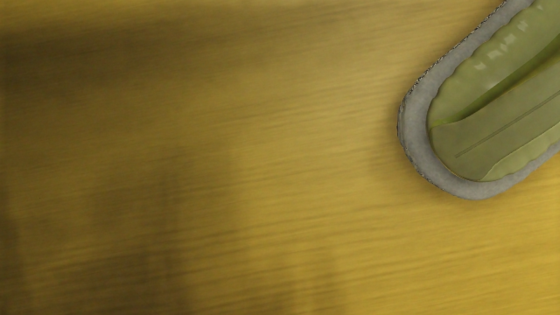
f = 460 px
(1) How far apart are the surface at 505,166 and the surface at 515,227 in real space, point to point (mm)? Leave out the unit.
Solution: 50
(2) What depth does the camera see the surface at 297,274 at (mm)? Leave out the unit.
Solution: 272
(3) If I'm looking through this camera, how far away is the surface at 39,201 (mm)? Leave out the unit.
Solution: 269
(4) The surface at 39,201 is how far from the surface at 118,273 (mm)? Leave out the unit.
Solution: 62
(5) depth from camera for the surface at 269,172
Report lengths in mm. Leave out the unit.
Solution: 269
